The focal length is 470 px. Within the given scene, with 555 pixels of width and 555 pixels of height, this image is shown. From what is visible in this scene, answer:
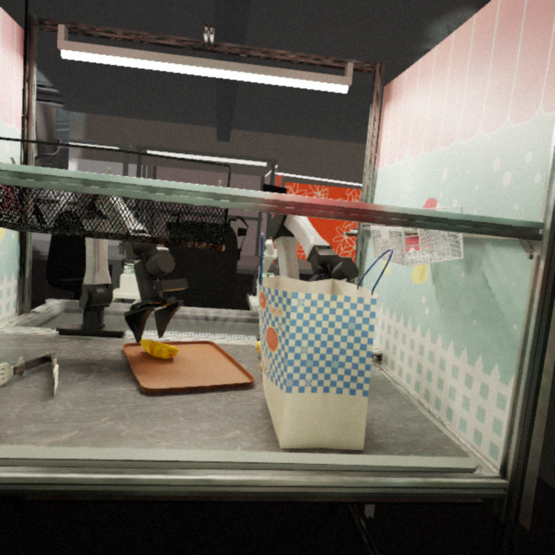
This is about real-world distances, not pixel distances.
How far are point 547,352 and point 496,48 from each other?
669mm

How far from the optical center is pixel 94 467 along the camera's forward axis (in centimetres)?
75.5

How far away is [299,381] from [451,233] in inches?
20.55

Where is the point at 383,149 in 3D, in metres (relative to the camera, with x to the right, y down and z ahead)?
(0.386, -0.464, 1.720)

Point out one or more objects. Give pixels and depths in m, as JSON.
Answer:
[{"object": "yellow long fake bread", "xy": [162, 350], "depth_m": 1.234}, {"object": "paper bag", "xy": [319, 367], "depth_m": 0.816}, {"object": "black wire basket", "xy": [18, 225], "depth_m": 0.714}, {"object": "brown tray", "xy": [165, 375], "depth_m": 1.129}]

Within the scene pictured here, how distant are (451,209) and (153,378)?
820mm

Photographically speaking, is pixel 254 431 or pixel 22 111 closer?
pixel 254 431

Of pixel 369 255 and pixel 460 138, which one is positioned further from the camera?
pixel 369 255

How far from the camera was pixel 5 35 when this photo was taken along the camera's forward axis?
4.662ft

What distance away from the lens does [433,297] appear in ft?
4.003

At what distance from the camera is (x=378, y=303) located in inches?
63.72

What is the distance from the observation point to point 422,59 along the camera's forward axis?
1428mm

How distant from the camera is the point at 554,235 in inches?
30.69

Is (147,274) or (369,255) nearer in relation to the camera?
(147,274)

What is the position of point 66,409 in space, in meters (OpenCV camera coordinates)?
(-0.399, 0.250, 0.897)

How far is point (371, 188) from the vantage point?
5.809 ft

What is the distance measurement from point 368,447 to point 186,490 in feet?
1.064

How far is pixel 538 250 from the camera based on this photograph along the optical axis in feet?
2.545
